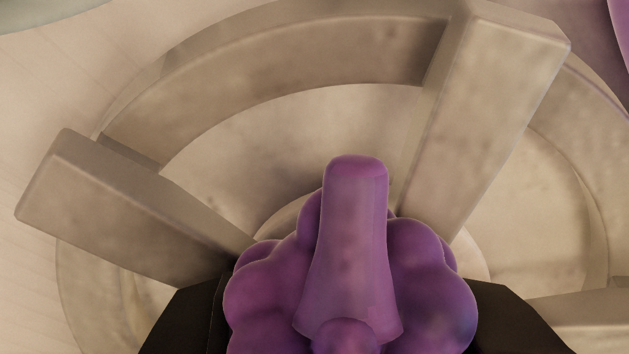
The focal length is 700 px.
Tell me the distance from the viewpoint to point (394, 56).
[A] 4.8 cm
[B] 18.7 cm
[C] 7.5 cm
[D] 11.8 cm
[D] 11.8 cm
Is point (408, 317) or is point (18, 330) the farther one from the camera?
[A] point (408, 317)
[B] point (18, 330)
[B] point (18, 330)
please estimate depth for point (418, 246)
[A] 20.8 cm
[B] 4.9 cm
[C] 2.4 cm
[D] 10.1 cm
[D] 10.1 cm
Point (570, 326) — depth?
[A] 13.4 cm
[B] 24.2 cm
[A] 13.4 cm
How far from the camera would you say point (464, 201) is?
[A] 19.0 cm
[B] 11.8 cm
[B] 11.8 cm
Give me the direct distance from point (18, 330) to point (464, 201).
[A] 24.9 cm
[B] 11.5 cm
[B] 11.5 cm
depth from camera for point (13, 144)
[A] 14.1 cm
[B] 34.7 cm
[C] 22.1 cm
[A] 14.1 cm
Estimate the true distance between point (13, 144) and point (408, 317).
[A] 2.1 cm
[B] 4.3 cm
[C] 9.0 cm
[C] 9.0 cm
